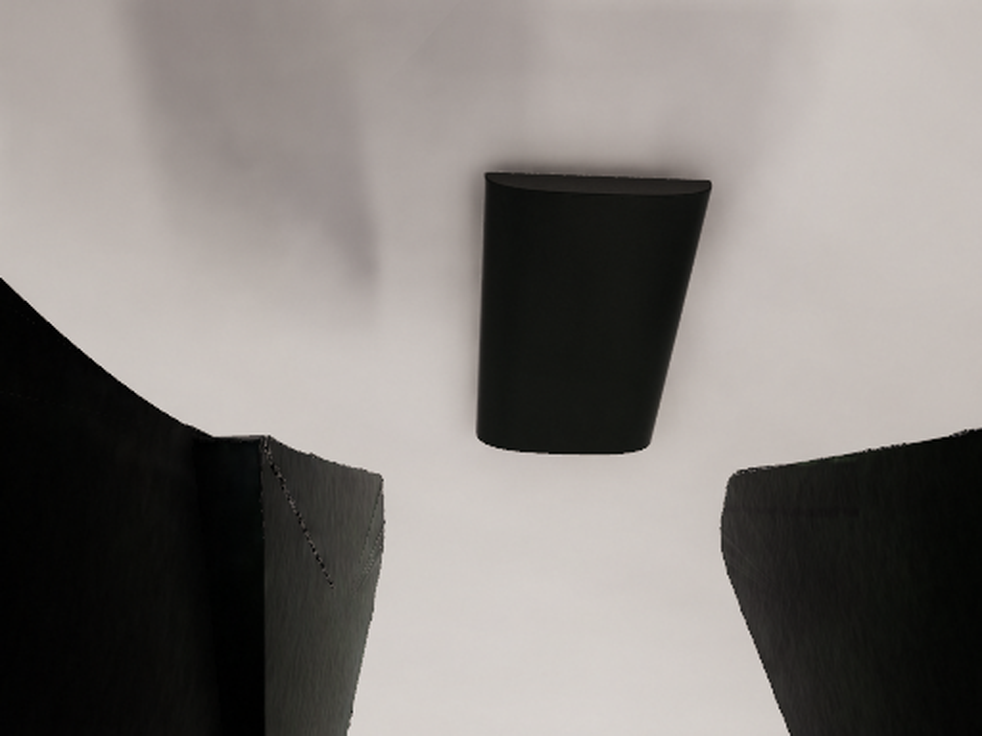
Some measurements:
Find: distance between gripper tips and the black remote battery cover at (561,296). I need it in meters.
0.043
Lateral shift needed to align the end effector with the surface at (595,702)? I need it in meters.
0.026 to the right
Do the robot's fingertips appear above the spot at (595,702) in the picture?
yes
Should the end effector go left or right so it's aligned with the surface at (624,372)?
right
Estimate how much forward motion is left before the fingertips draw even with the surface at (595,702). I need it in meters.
0.072
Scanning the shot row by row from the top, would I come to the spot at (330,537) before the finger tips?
no
